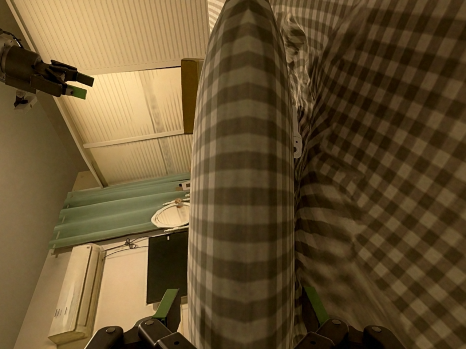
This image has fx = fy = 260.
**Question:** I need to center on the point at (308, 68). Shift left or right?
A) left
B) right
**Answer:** B)

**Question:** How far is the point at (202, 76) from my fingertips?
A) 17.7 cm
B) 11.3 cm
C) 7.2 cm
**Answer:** A)

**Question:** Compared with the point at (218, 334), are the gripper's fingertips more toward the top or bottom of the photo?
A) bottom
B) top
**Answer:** B)

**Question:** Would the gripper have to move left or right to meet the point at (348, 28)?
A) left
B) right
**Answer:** B)

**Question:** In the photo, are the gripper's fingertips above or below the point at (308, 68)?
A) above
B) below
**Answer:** B)

